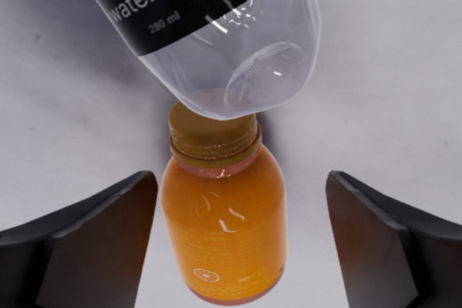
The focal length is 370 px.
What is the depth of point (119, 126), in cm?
19.6
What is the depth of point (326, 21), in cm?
16.4
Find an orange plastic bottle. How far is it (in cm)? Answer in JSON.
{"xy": [234, 255], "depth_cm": 17.3}
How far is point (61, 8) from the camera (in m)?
0.15
